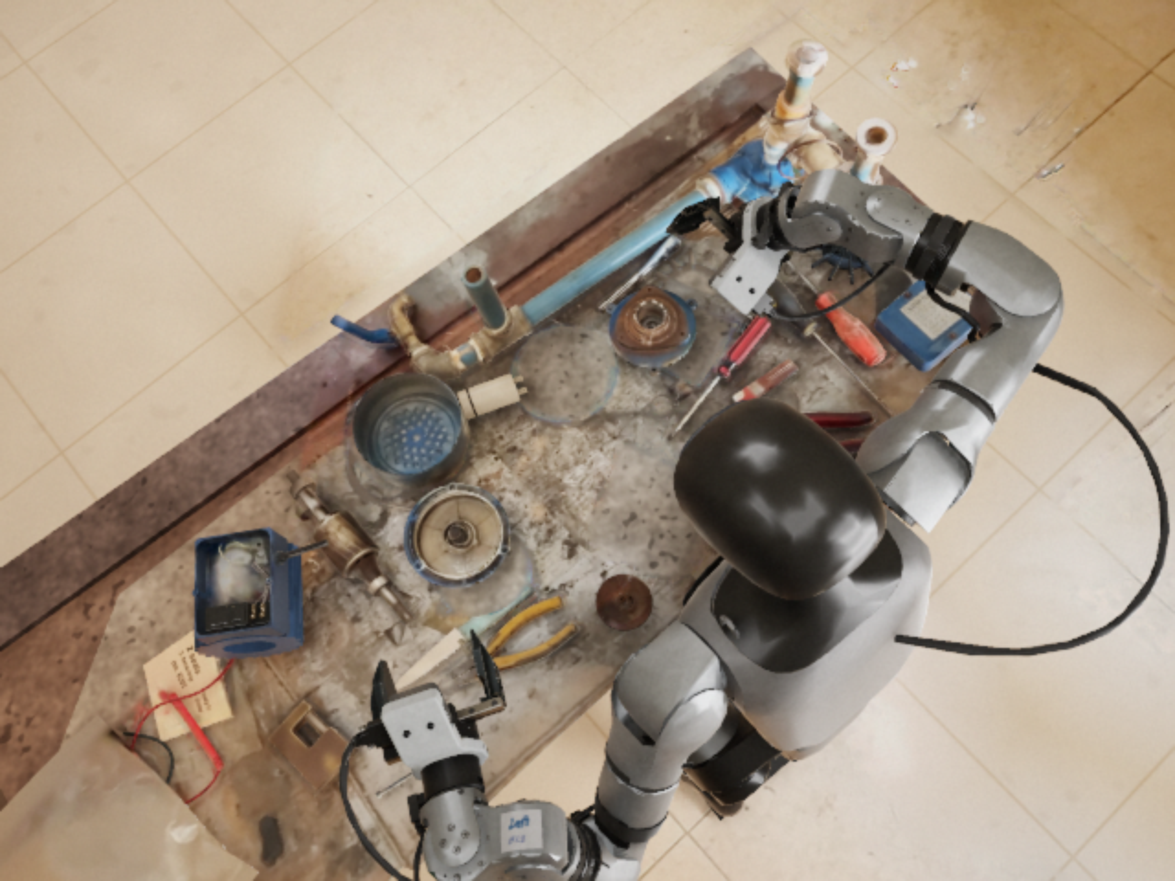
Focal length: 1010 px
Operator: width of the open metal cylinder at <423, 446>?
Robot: 133 mm.
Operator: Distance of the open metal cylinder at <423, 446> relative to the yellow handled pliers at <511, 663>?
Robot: 273 mm.
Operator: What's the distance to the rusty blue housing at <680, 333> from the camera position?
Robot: 1144 mm.
